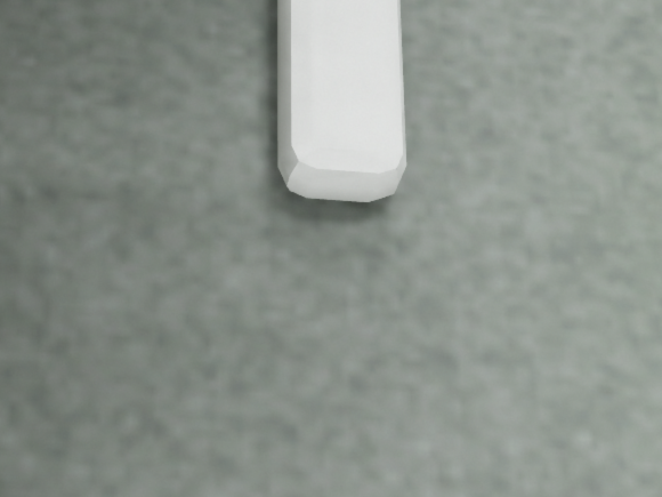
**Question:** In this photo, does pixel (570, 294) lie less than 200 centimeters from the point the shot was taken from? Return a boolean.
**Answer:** true

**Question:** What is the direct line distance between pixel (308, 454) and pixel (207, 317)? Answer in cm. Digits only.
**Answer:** 7.9

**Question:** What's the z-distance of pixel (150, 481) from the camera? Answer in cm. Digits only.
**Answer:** 68.5

